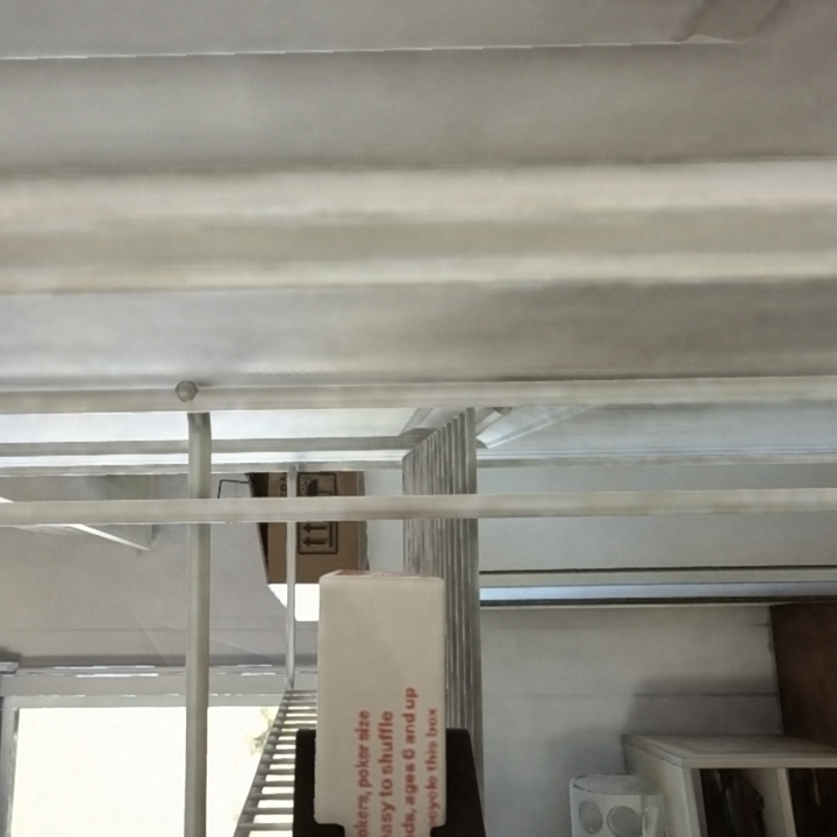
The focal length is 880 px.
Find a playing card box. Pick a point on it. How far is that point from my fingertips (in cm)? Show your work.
Where the fingertips would meet: pixel (383, 780), depth ≈ 13.1 cm
Playing card box: pixel (364, 741), depth ≈ 11.2 cm
Forward = object depth - fingertip depth = 11.2 - 13.1 = -1.9 cm
Right of the fingertips ≈ -0.3 cm
Down from the fingertips ≈ -1.3 cm
Straight-line distance = sqrt(forward^2 + right^2 + down^2) = sqrt((-1.9)^2 + (-0.3)^2 + (-1.3)^2) = 2.3 cm
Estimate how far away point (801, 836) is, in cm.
153.3
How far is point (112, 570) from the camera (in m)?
1.70
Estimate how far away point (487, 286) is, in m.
0.10
